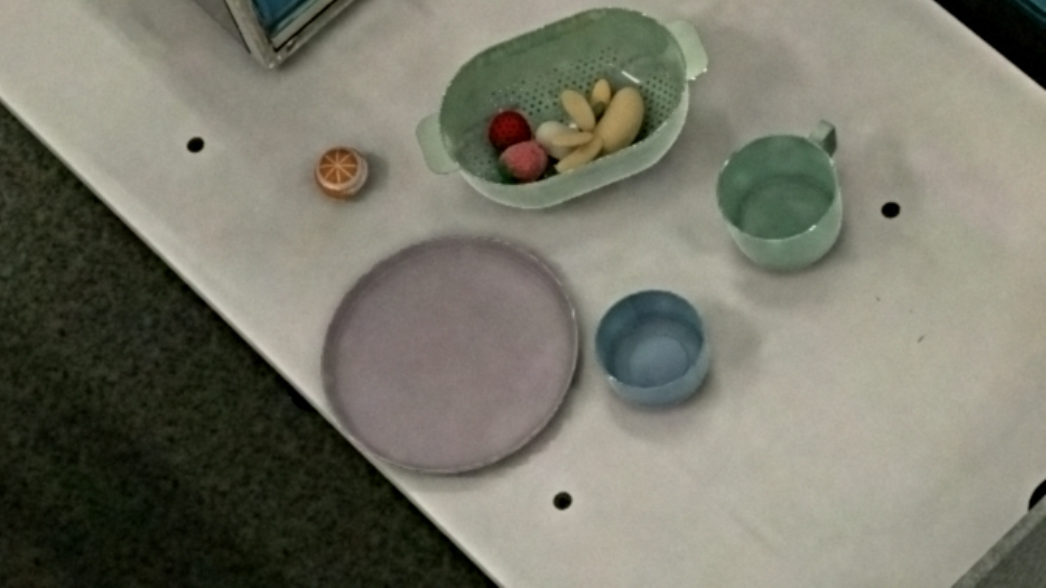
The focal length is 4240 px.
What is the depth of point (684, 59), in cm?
437.5
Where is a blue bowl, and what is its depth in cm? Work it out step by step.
Location: (663, 350)
Edges: (627, 295), (680, 401)
Span in the image = sqrt((680 - 627)**2 + (401 - 295)**2) = 119 px
Real span ~ 12.0 cm
Distance = focal length * real span / span in the image = 4240 * 12.0 / 119 = 427.6 cm
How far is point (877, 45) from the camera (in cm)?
445.0
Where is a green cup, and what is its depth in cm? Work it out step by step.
Location: (777, 218)
Edges: (775, 133), (782, 268)
Span in the image = sqrt((782 - 775)**2 + (268 - 133)**2) = 135 px
Real span ~ 13.8 cm
Distance = focal length * real span / span in the image = 4240 * 13.8 / 135 = 433.4 cm
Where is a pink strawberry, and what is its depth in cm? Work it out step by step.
Location: (526, 165)
Edges: (498, 163), (546, 163)
Span in the image = 546 - 498 = 48 px
Real span ~ 5.0 cm
Distance = focal length * real span / span in the image = 4240 * 5.0 / 48 = 441.7 cm
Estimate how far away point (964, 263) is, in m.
4.296
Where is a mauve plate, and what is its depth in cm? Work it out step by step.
Location: (487, 339)
Edges: (358, 445), (541, 262)
Span in the image = sqrt((541 - 358)**2 + (445 - 262)**2) = 259 px
Real span ~ 26.9 cm
Distance = focal length * real span / span in the image = 4240 * 26.9 / 259 = 440.4 cm
